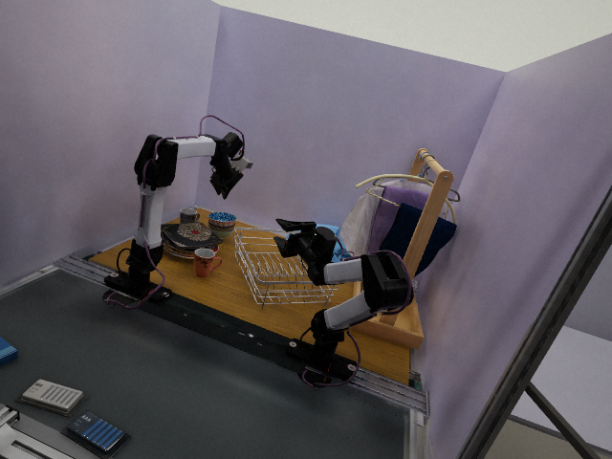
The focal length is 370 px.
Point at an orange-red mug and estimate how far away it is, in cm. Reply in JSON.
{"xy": [202, 269], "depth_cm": 128.8}
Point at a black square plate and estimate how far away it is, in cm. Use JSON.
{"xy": [172, 231], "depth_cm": 146.4}
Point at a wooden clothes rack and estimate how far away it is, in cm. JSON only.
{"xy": [428, 223], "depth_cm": 109.4}
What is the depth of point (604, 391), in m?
1.267
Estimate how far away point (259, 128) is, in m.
1.732
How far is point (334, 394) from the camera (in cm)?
96.2
